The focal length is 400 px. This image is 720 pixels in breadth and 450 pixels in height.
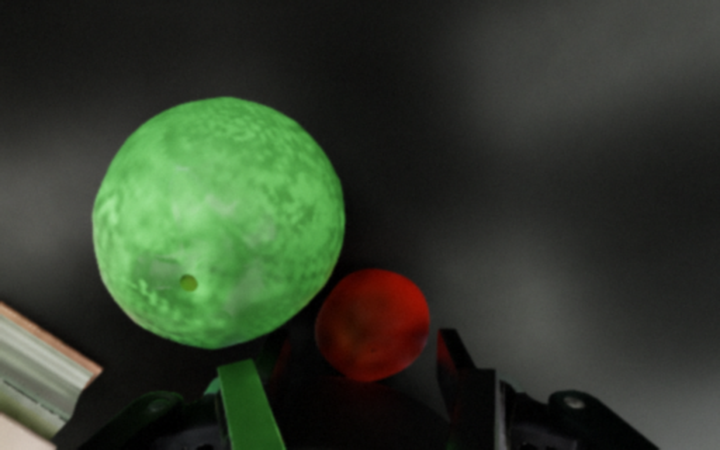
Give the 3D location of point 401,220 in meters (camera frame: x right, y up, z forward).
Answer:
(0.018, 0.002, 0.172)

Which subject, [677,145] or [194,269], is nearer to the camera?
[194,269]

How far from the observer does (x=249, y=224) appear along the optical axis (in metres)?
0.10

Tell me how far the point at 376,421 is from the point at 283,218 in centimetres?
9.0

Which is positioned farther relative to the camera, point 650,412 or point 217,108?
point 650,412

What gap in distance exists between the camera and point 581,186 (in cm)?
16.5

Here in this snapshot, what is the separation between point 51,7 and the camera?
14.4 centimetres

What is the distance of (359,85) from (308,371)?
0.463ft

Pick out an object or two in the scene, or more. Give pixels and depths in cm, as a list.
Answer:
- green ball (260,217): 9.9 cm
- small red ball (394,328): 14.9 cm

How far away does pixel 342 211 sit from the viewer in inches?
4.99

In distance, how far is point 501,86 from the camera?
15.1 centimetres

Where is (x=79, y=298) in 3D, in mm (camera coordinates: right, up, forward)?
(-133, -35, 191)

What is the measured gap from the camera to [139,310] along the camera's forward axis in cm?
10.7

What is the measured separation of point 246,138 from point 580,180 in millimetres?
134

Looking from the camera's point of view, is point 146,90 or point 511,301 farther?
point 511,301

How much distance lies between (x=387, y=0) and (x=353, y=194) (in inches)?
2.86

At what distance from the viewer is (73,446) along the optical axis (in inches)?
9.02

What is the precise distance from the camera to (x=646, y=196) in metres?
0.17
